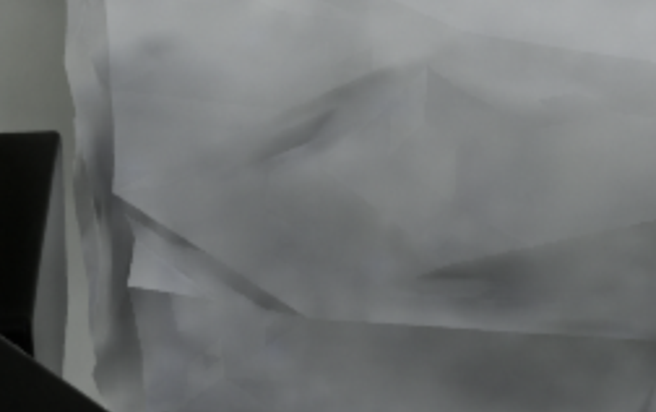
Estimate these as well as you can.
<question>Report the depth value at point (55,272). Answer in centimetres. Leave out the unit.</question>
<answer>14.6</answer>
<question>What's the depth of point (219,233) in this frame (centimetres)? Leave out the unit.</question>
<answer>14.5</answer>
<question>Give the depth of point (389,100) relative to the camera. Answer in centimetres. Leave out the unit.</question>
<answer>14.6</answer>
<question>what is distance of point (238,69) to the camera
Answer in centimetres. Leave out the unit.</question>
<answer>15.0</answer>
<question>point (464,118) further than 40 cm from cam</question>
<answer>no</answer>
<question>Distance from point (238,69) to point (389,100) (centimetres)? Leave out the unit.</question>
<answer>1.5</answer>
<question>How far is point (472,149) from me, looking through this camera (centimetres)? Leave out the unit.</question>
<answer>14.3</answer>
